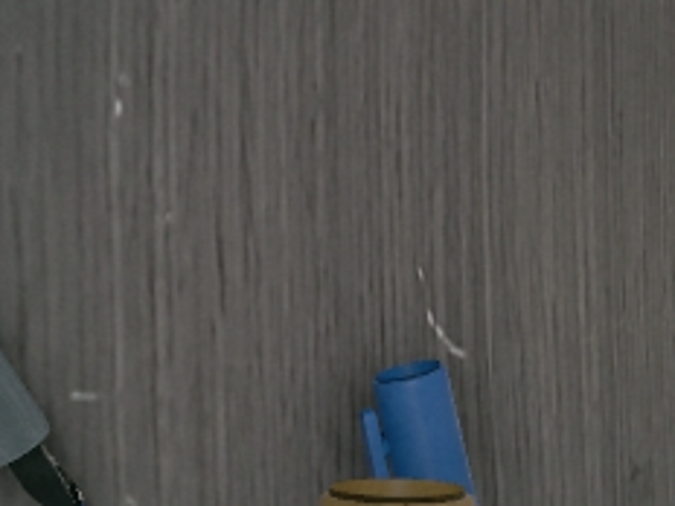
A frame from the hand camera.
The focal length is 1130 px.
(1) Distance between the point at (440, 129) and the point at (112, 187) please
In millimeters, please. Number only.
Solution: 65
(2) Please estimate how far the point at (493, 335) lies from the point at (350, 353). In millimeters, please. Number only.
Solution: 33
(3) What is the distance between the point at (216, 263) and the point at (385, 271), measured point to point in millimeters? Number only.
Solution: 33
